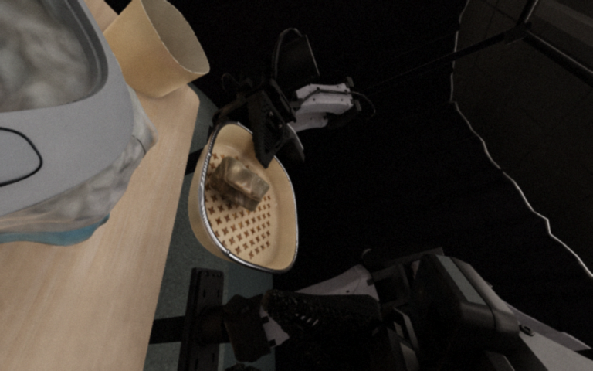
1. Say how much deeper the surface at <200, 116> sits than the tea bag at pixel <238, 192>. Measure in centimeters. Format: JSON
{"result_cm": 145}
2. Say how much deeper the surface at <335, 207> sits than the surface at <390, 304>. Measure in centimeters. Format: JSON
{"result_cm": 166}
3. Say how much deeper the surface at <411, 271> sits than the surface at <34, 29>. Measure in centimeters. Format: JSON
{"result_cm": 20}
